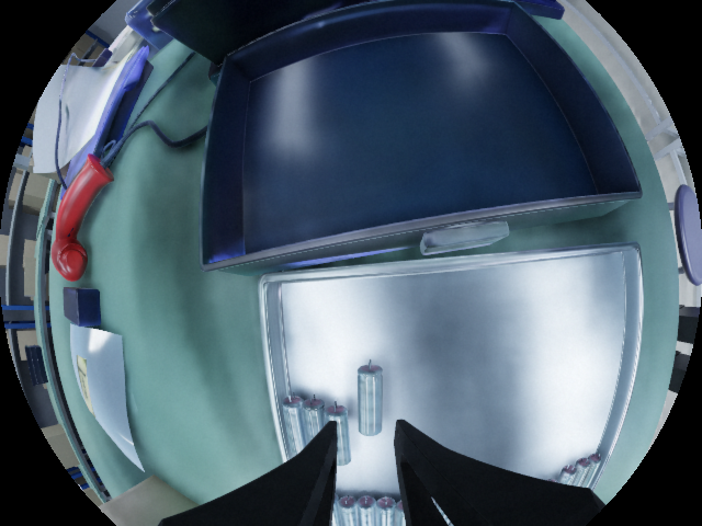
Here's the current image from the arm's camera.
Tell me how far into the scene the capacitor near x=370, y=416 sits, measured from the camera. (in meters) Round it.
0.11 m.

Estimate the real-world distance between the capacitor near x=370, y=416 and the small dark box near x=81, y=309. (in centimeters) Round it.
39 cm.

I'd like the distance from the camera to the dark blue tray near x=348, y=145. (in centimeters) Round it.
14 cm.

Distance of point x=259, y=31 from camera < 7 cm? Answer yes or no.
No.

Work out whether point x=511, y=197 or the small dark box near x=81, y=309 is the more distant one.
The small dark box near x=81, y=309.

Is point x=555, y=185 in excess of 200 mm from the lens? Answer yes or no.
No.

